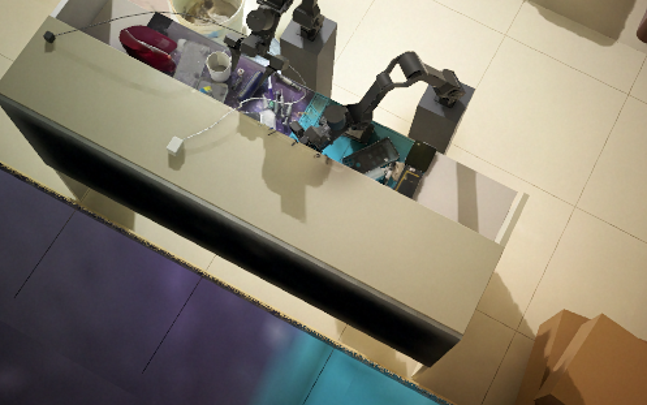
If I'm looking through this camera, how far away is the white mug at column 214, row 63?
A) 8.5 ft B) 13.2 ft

A

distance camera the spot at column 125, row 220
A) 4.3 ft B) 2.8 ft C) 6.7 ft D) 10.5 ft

D

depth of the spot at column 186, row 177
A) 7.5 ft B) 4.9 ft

A

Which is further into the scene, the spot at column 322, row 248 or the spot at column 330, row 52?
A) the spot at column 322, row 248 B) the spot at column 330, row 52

B

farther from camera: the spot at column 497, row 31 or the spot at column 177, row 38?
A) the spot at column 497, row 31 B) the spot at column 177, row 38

A

